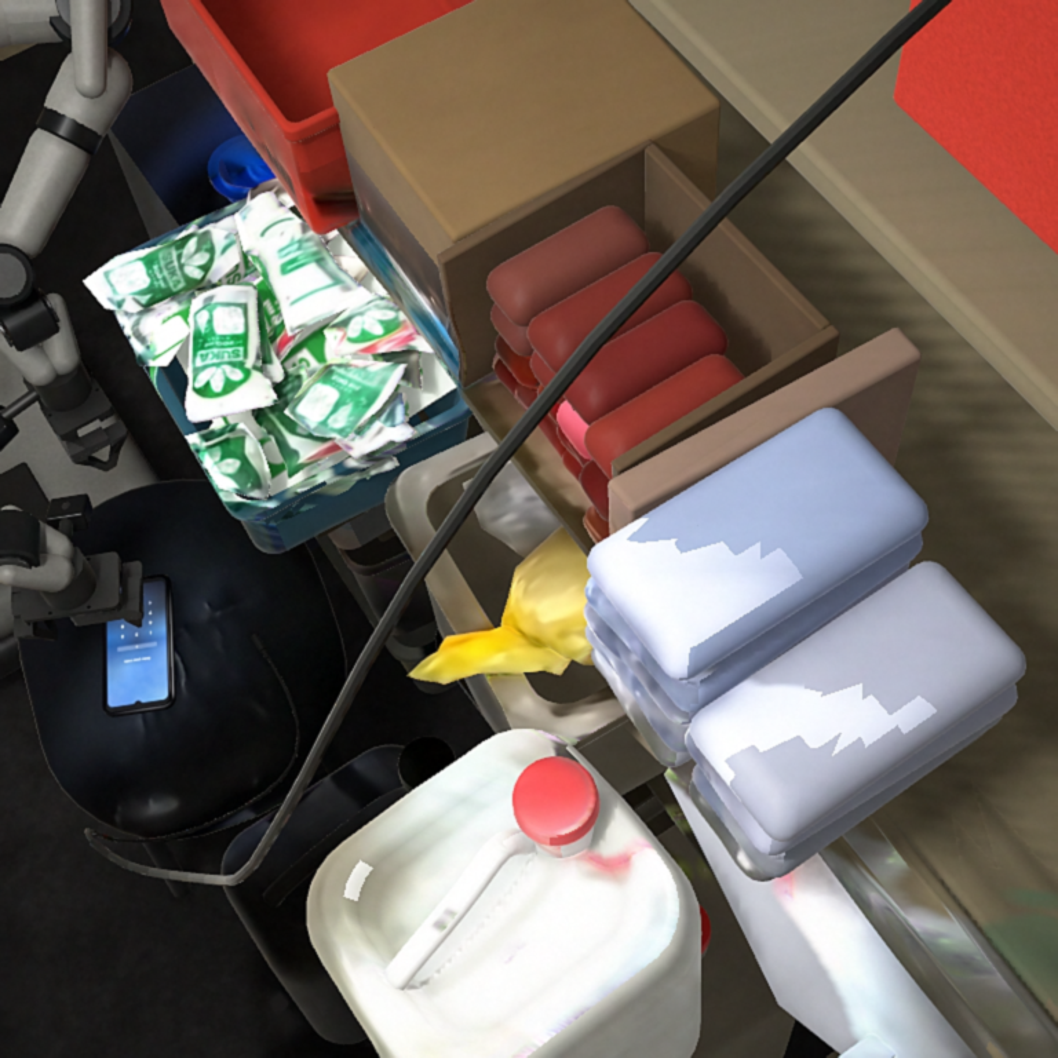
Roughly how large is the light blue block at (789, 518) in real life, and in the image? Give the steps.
True span ≈ 21.5 cm
Edges: (626, 622), (884, 458)
Apparent span = √((884 − 626)² + (622 − 458)²) = 306 px
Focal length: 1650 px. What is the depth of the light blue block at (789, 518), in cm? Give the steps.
Distance from the camera = focal length × true span / apparent span = 1650 × 21.5 / 306 = 115.9 cm
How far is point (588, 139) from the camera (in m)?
1.311
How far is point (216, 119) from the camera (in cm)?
188.1
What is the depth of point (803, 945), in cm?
133.1
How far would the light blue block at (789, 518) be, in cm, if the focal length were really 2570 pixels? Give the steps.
Distance from the camera = focal length × true span / apparent span = 2570 × 21.5 / 306 = 180.6 cm
